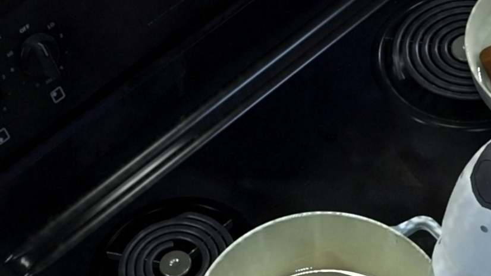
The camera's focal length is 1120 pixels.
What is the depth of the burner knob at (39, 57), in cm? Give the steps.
Actual span ~ 4.3 cm
Edge pixels: (39, 33), (39, 76)
Apparent span = 76 - 33 = 43 px
Depth = focal length * actual span / apparent span = 1120 * 4.3 / 43 = 112.0 cm
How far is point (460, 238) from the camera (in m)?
0.765
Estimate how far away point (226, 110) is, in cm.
135.2
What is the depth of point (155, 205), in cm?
128.3
